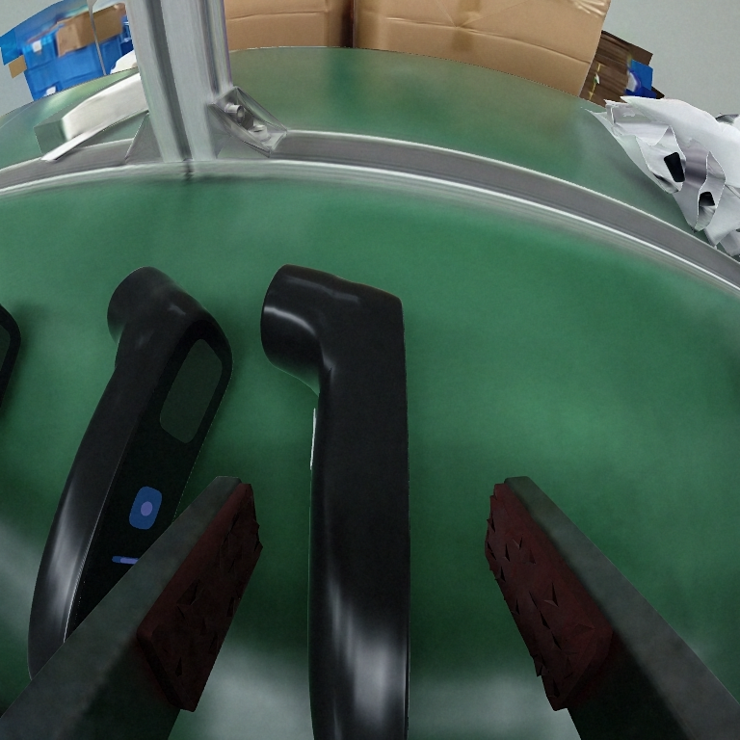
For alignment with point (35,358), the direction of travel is left.
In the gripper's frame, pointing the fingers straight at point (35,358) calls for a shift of 160 millimeters left and 25 millimeters up.
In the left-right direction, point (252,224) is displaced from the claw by 60 millimeters left.
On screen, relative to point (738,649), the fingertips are higher.
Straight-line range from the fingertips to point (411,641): 58 millimeters.
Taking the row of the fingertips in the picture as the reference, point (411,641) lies below it.
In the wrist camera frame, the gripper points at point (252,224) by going up.
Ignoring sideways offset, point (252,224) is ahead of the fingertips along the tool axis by 120 millimeters.
